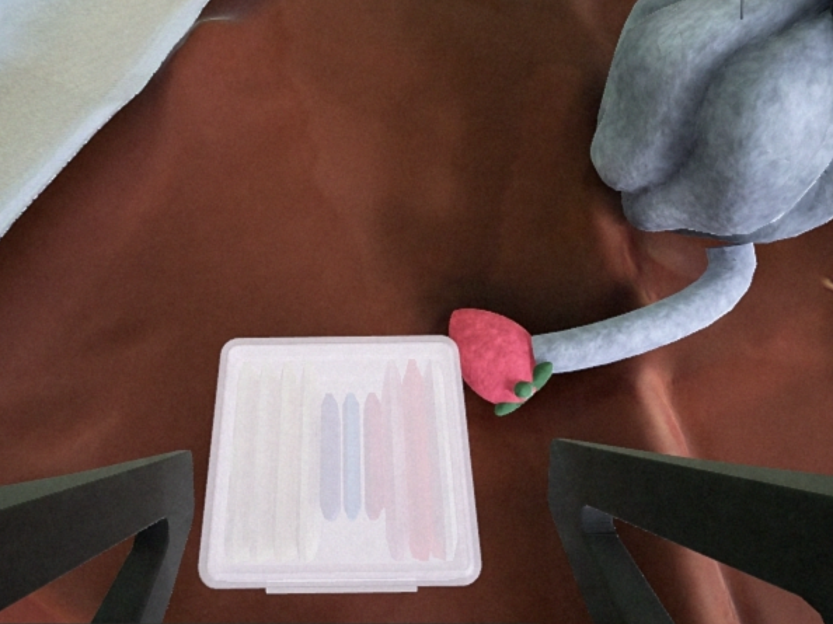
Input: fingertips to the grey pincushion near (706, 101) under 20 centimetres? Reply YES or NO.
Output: YES
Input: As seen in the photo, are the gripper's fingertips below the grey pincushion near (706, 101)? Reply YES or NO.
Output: YES
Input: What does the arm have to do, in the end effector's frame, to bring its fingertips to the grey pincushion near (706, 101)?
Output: right 8.0 centimetres, up 7.9 centimetres, forward 2.7 centimetres
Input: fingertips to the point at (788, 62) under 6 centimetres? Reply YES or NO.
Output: NO
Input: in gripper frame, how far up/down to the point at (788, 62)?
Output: up 8.5 centimetres
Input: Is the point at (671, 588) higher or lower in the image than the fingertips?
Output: lower
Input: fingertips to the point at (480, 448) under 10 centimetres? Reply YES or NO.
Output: YES
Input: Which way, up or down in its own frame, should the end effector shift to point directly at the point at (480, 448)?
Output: down
